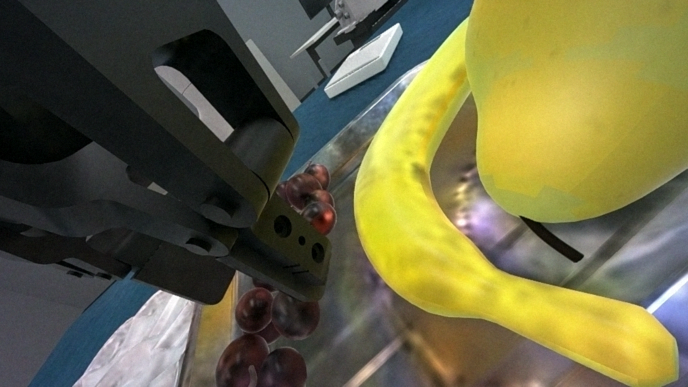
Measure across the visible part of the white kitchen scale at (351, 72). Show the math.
True span ≈ 13.0 cm
Edge pixels: (324, 90), (398, 40)
Span in the image = √((398 − 324)² + (90 − 40)²) = 89 px
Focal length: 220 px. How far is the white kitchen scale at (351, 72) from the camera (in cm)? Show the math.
Depth = focal length × true span / span in the image = 220 × 13.0 / 89 = 32.1 cm
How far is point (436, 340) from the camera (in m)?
0.071
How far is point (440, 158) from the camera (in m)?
0.121
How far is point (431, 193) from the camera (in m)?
0.085
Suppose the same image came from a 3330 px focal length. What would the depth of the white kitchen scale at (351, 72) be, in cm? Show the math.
Depth = focal length × true span / span in the image = 3330 × 13.0 / 89 = 486.4 cm
